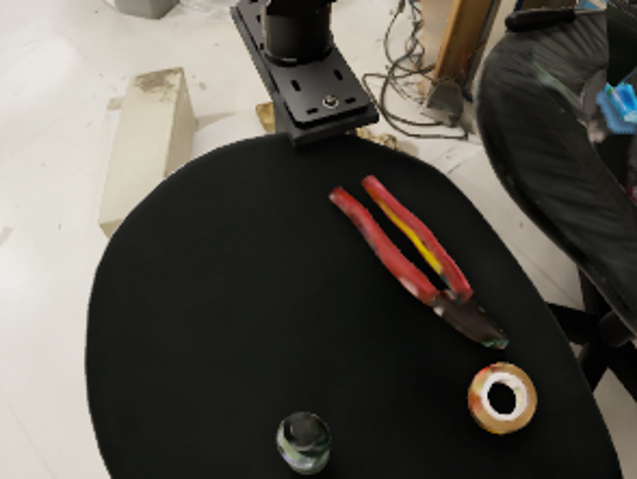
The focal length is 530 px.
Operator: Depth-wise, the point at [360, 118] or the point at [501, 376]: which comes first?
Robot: the point at [501, 376]
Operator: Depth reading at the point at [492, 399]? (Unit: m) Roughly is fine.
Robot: 0.36 m
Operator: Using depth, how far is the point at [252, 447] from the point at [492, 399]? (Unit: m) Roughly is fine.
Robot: 0.18 m
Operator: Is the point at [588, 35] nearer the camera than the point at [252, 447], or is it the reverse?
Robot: the point at [252, 447]
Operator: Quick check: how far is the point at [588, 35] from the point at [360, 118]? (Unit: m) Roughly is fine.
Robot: 0.29 m
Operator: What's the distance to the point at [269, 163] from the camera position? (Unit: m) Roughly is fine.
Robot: 0.45 m
